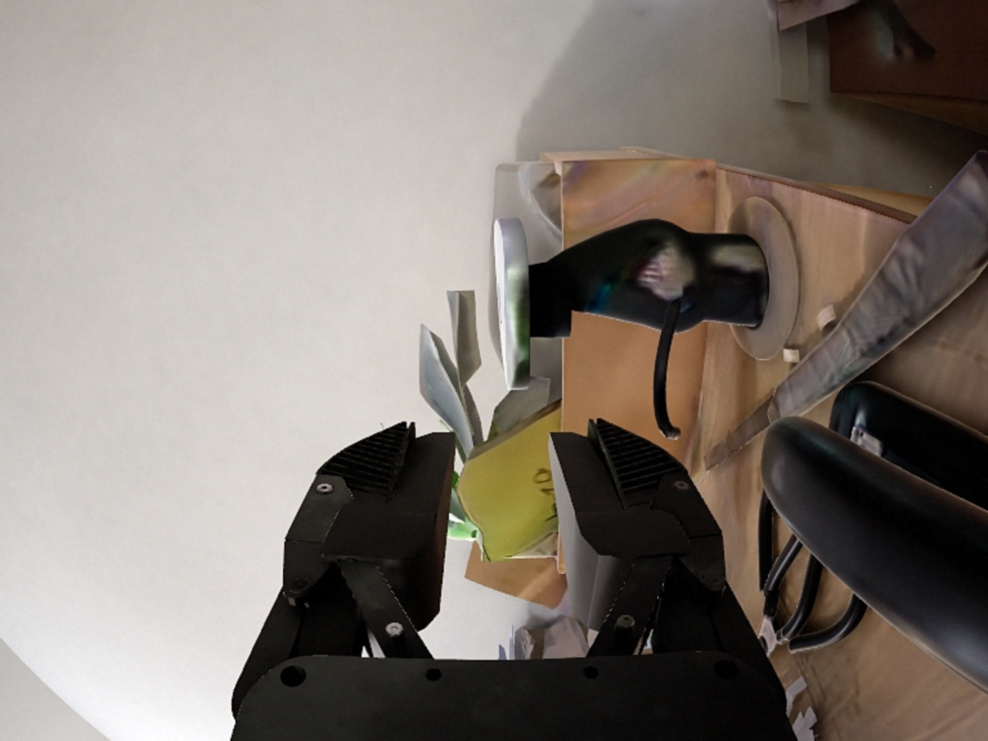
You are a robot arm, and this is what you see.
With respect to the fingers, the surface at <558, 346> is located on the right.
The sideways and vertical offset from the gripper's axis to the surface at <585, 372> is 6 centimeters right and 3 centimeters down.
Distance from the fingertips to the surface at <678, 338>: 20 centimeters.
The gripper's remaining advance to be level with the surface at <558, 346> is 25 centimeters.
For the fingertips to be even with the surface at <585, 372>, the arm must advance 16 centimeters.
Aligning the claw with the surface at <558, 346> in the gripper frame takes 5 centimeters right and 4 centimeters down.
